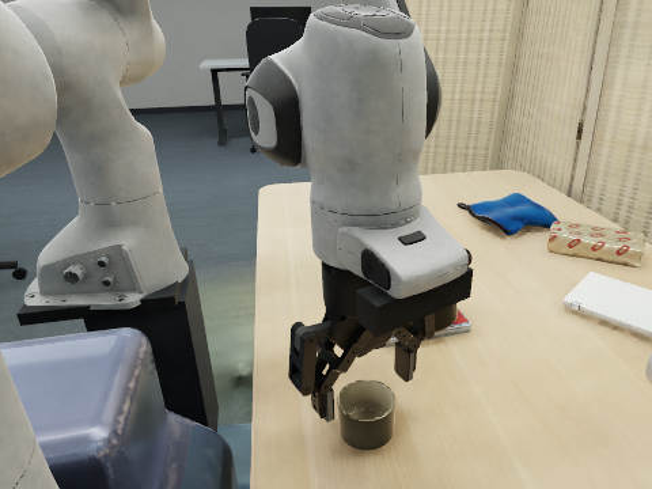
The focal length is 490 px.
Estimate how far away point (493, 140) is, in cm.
161.0
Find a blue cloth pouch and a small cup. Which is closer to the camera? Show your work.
Blue cloth pouch: pixel (501, 209), depth: about 96.3 cm
Small cup: pixel (357, 408), depth: about 50.3 cm
Depths: 50.3 < 96.3
Answer: small cup
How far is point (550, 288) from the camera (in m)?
0.733
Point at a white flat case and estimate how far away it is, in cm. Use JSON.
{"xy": [633, 309], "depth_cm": 64.7}
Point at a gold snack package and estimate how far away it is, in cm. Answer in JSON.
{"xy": [573, 241], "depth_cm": 82.3}
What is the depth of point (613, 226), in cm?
94.8
